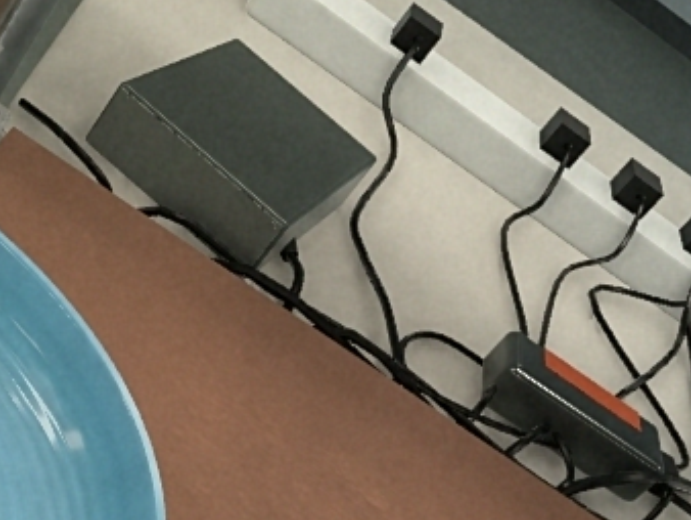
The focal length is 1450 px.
What's the distance from my viewpoint to the point at column 33, row 113? Roughly is fine.
64 centimeters
What's the distance between the point at column 608, row 326 and the point at column 624, row 328? Roughly is fine.
3 centimeters
How far off is the point at column 33, row 113 from the point at column 262, row 312? Roughly is fine.
14 centimeters
